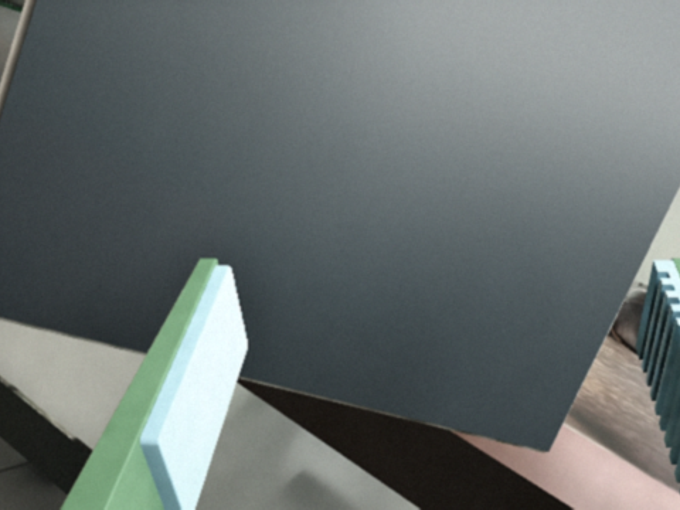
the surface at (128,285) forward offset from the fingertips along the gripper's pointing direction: 1.7 cm
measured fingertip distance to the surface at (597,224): 7.0 cm
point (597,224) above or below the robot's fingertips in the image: above
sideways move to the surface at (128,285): 7.5 cm to the left
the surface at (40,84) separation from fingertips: 9.8 cm
